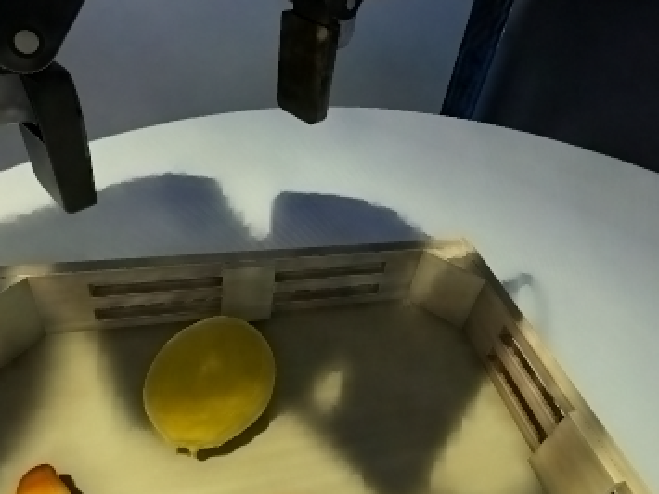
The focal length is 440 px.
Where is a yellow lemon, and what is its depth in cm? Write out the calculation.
Pixel: (193, 415)
Endpoints: (175, 336), (244, 429)
Size in the image = √((244 - 175)² + (429 - 336)²) = 116 px
Actual size ≈ 5.3 cm
Depth = focal length · actual size / size in the image = 440 · 5.3 / 116 = 20.1 cm
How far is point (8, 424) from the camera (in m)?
0.208
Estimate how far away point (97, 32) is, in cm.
85.8
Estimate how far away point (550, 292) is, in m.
0.349
